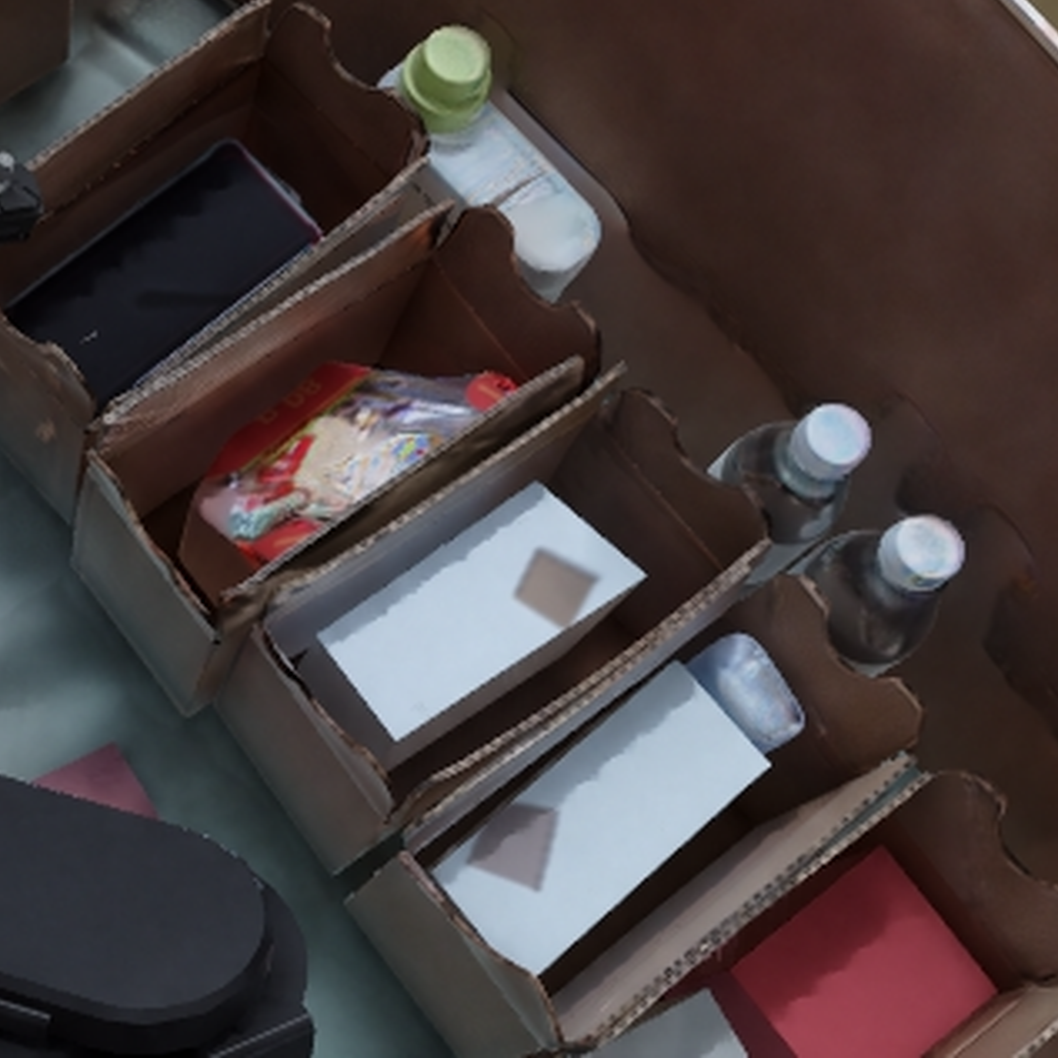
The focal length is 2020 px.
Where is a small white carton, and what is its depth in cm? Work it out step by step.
Location: (662, 765)
Edges: (546, 764), (647, 877)
Span in the image = √((647 − 546)² + (877 − 764)²) = 152 px
Physical span ≈ 6.7 cm
Distance from the camera = focal length × physical span ÷ span in the image = 2020 × 6.7 ÷ 152 = 89.0 cm
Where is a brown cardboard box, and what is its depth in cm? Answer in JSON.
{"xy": [929, 832], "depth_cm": 94.0}
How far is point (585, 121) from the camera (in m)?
1.020
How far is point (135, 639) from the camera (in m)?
1.062
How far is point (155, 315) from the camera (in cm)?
104.0
